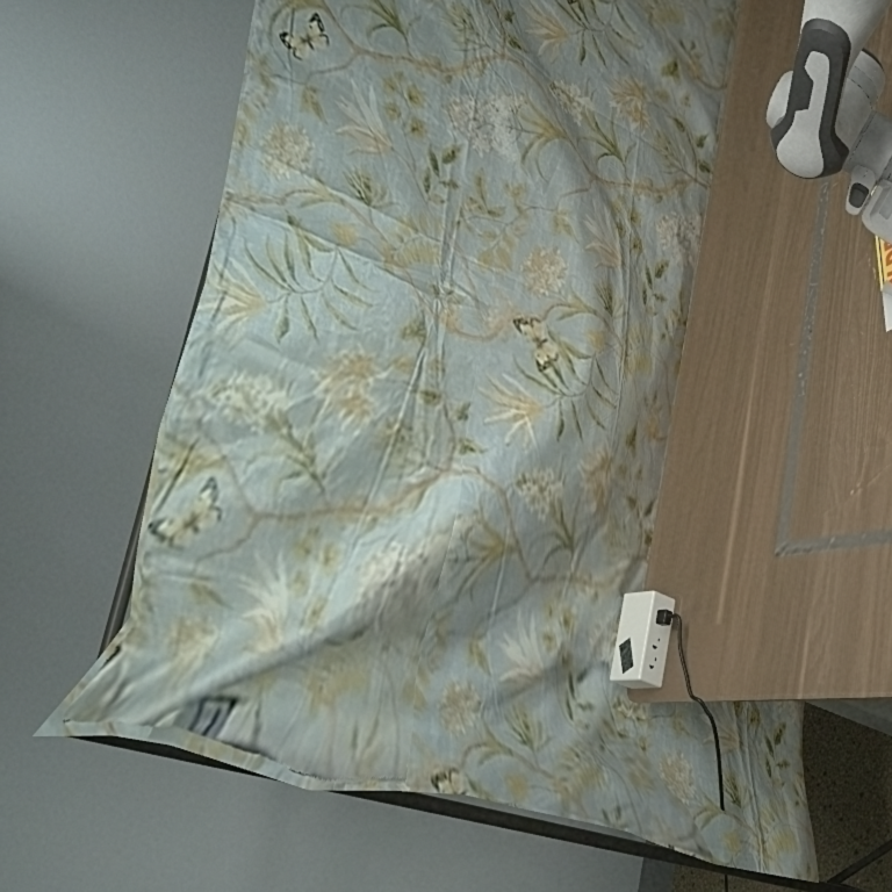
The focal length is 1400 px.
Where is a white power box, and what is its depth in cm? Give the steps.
Location: (644, 662)
Opposite edges: (634, 688), (650, 591)
Apparent size = √((650 − 634)² + (688 − 591)²) = 98 px
Physical size ≈ 14.8 cm
Distance from the camera = focal length × physical size / apparent size = 1400 × 14.8 / 98 = 211.4 cm
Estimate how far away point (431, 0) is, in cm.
211.4
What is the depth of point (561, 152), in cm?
219.9
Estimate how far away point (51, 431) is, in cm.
237.2
